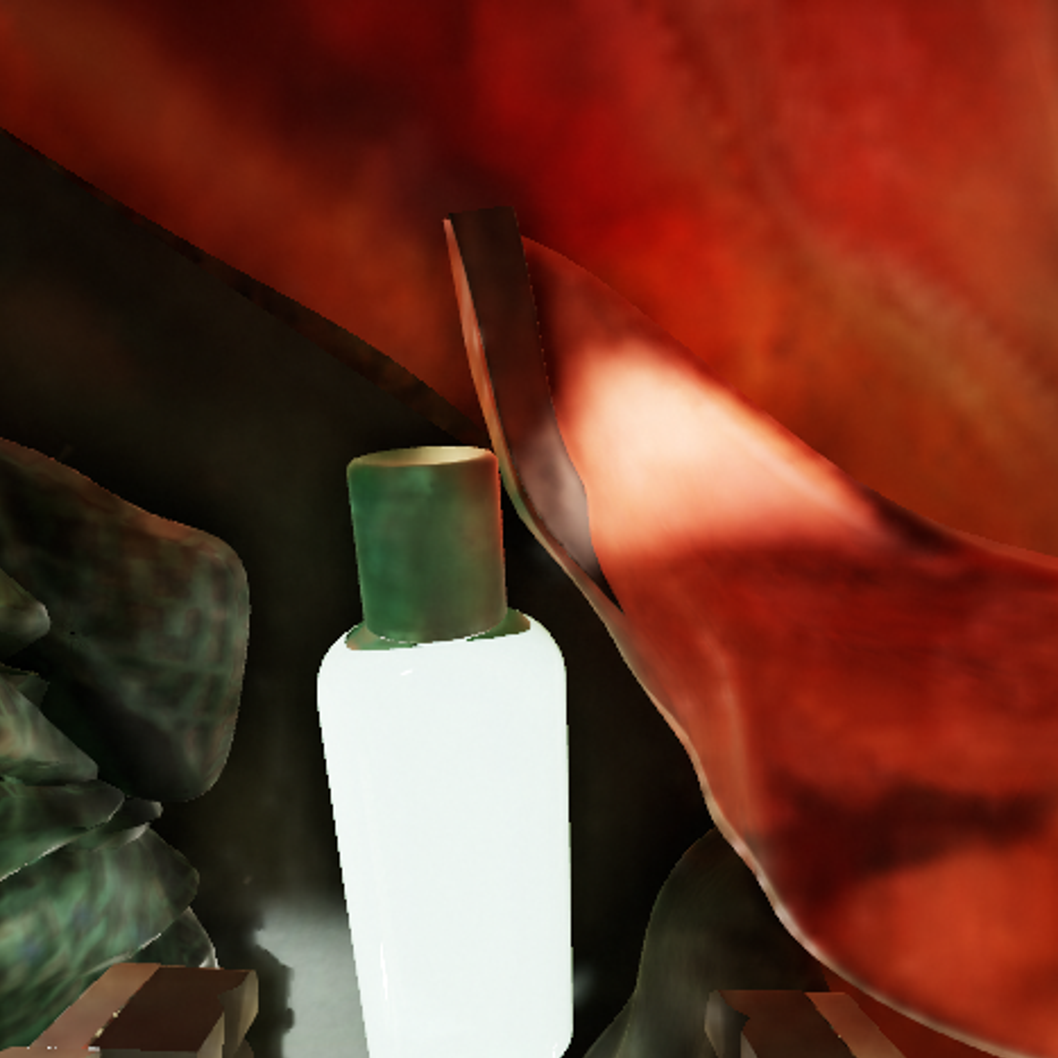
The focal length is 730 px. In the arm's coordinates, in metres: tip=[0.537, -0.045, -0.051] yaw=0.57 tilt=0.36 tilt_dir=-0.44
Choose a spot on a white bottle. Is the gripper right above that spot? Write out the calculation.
White bottle: at (472, 859)
Going straight down, the gripper lands at: (445, 846)
Error right in the picture ≈ 0.005 m
Error up in the picture ≈ -0.003 m
Picture right, in the arm's axes = (cos(yaw), sin(yaw)) = (cos(0.57), sin(0.57)) = (0.842, 0.540)
Picture up, in the arm's axes = (-sin(yaw), cos(yaw)) = (-0.540, 0.842)
Move = error right × picture right + error up × picture up = 0.005 × (0.842, 0.540) + (-0.003) × (-0.540, 0.842) = (0.006, 0.000) m
Target = tip + move = (0.537, -0.045) + (0.006, 0.000) = (0.543, -0.045) m
Length of the move = √(0.006² + 0.000²) = 0.006 m
Lined up (within 0.02 m)? 0.006 < 0.02, so yes
